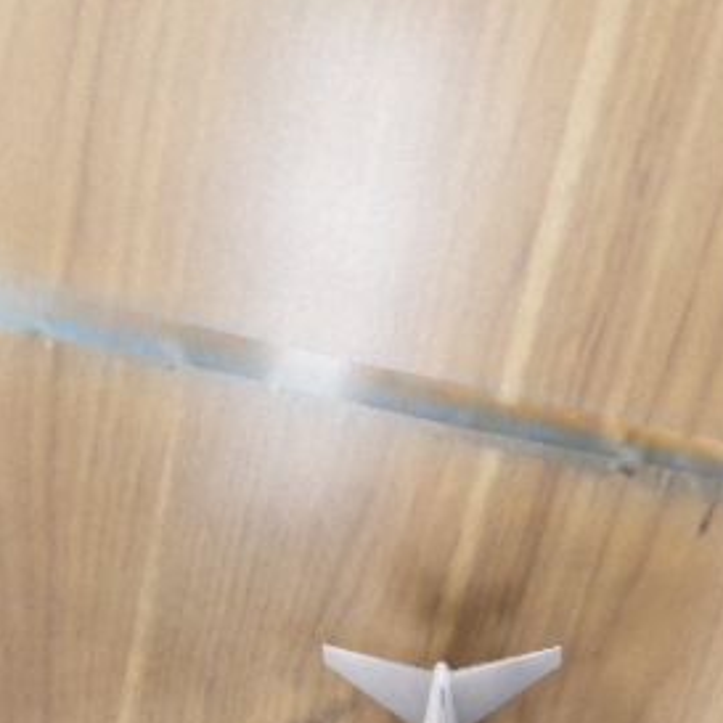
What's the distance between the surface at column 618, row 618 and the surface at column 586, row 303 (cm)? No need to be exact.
Approx. 12 cm

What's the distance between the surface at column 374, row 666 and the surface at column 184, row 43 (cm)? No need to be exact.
Approx. 19 cm

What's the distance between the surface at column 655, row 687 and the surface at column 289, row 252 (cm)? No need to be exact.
Approx. 21 cm

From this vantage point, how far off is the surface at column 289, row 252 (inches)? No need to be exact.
Approx. 7 in

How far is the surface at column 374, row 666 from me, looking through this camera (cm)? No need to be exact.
Approx. 12 cm

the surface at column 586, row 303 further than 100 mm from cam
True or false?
True

